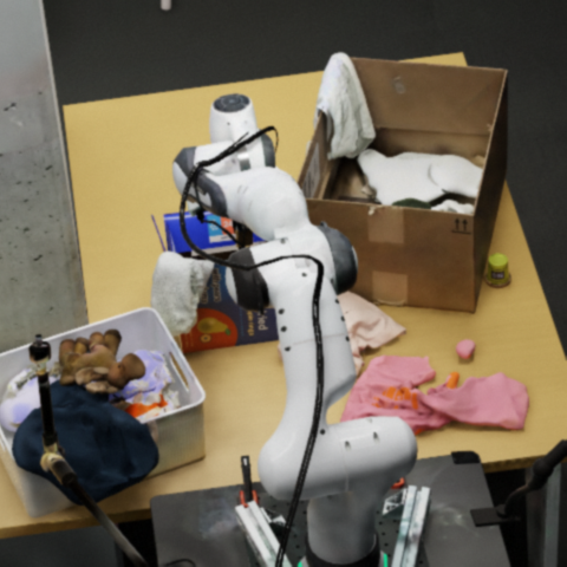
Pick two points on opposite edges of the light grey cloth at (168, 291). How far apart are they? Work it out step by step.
Physical span ≈ 9.8 cm
Opposite edges: (152, 286), (199, 301)
Apparent span = √((199 − 152)² + (301 − 286)²) = 49 px
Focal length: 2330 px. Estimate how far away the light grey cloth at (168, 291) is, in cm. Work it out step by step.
Depth = focal length × physical span / apparent span = 2330 × 9.8 / 49 = 466.0 cm
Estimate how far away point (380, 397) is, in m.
4.480
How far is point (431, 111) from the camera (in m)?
4.892
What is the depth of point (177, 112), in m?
5.213
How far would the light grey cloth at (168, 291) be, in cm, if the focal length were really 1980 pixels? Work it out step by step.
Depth = focal length × physical span / apparent span = 1980 × 9.8 / 49 = 396.0 cm
